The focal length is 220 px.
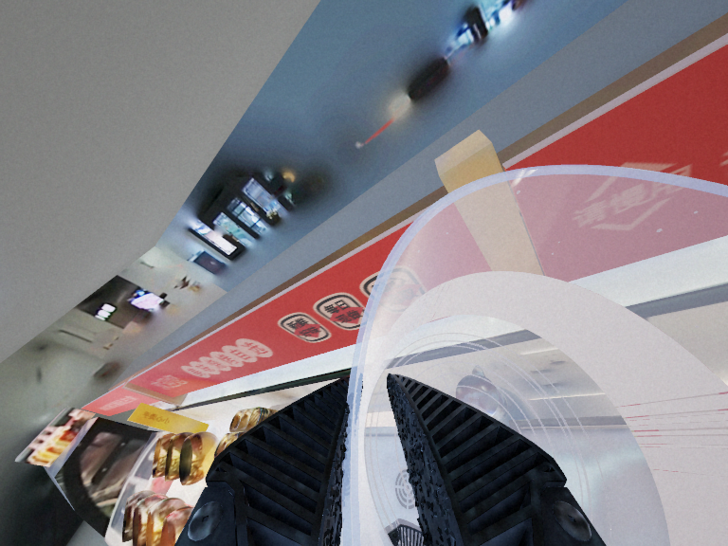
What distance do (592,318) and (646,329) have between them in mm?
36

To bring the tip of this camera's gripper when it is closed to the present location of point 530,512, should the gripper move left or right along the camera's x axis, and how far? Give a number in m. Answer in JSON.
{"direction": "right", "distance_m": 0.025}

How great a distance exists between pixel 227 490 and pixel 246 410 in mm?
1009

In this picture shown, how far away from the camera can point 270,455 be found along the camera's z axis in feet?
0.165

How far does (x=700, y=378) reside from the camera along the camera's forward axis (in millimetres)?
189

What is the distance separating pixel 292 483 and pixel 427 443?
0.099 feet

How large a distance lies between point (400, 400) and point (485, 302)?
259 millimetres

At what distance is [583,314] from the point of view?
0.243 metres

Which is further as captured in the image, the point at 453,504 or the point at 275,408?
the point at 275,408

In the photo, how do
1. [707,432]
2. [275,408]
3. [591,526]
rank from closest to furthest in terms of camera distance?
[591,526] → [707,432] → [275,408]

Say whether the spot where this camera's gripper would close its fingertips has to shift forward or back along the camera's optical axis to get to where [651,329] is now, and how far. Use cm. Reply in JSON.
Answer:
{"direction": "forward", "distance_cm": 11.5}

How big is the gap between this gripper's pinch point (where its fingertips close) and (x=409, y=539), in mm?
293

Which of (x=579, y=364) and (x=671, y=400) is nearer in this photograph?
(x=671, y=400)

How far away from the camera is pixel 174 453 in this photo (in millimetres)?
1170

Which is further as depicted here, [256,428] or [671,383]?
[671,383]

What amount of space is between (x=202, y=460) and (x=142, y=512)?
0.540m

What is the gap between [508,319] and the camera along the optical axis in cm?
30.5

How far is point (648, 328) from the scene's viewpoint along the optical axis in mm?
208

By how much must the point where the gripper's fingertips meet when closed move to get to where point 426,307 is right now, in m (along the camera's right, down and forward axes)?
(0.068, 0.001, 0.171)

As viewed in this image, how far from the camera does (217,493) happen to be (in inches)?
1.71

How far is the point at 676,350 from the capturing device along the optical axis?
19.8 cm

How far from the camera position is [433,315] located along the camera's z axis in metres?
0.296

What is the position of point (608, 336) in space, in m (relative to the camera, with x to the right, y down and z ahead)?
(0.257, 0.067, 0.237)

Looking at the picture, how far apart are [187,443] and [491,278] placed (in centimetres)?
167.5

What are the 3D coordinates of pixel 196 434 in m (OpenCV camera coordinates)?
(-0.850, 0.821, 1.143)

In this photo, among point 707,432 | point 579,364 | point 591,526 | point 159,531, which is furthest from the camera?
point 159,531

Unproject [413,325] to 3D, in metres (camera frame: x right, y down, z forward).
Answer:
(0.064, 0.068, 0.289)
